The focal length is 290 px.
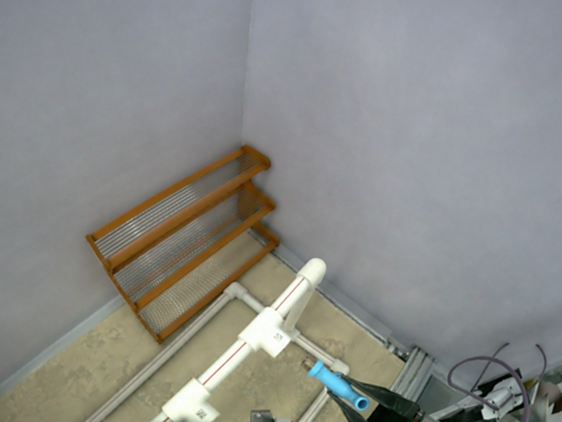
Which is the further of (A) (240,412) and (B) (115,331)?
(B) (115,331)

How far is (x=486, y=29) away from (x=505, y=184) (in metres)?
0.247

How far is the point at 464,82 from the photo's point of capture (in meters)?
0.353

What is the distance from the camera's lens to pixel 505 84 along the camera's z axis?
0.308m

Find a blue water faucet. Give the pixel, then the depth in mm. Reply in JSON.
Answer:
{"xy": [337, 389], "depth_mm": 338}

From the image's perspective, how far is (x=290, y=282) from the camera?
86.7cm

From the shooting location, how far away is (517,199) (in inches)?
14.80

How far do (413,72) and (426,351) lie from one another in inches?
30.17

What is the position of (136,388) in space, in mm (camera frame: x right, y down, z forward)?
(-371, 454, 592)

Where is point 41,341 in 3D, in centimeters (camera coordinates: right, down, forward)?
(-67.6, 36.8, 57.4)

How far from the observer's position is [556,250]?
0.350 metres

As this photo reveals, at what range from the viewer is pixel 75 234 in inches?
20.99

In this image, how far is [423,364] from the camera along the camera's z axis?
0.715 meters

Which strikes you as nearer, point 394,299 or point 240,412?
point 240,412

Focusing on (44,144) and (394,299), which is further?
(394,299)

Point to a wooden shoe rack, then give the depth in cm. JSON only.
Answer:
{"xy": [182, 229], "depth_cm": 76.4}

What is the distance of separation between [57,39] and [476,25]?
61.2 centimetres

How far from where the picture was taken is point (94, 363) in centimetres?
60.7

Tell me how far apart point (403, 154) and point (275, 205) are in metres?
0.445
